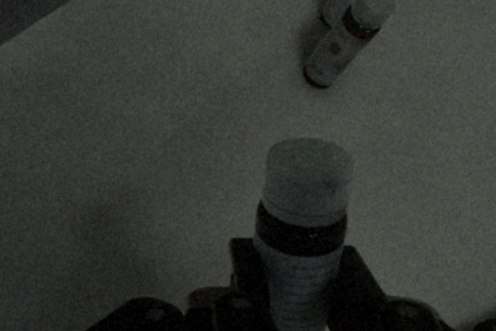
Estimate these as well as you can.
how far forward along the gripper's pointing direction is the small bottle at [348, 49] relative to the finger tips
Looks like 22 cm.
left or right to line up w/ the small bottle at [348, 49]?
Right, I think.
